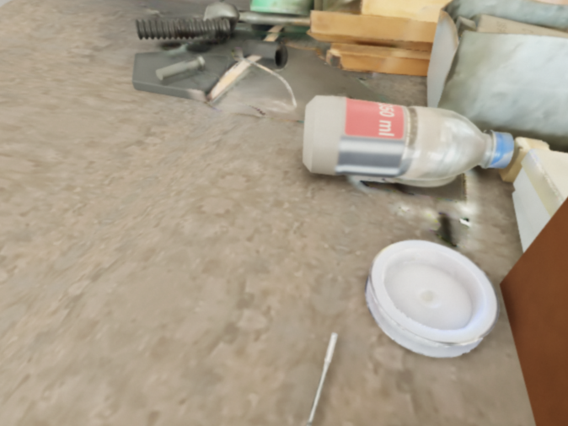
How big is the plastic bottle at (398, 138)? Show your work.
True span ~ 16.7 cm
Edges: (304, 133), (496, 145)
Span in pixels = sqrt((496 - 304)**2 + (145 - 133)**2) = 192 px
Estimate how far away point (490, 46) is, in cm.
28.7
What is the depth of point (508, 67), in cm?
29.4
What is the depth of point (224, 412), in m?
0.162
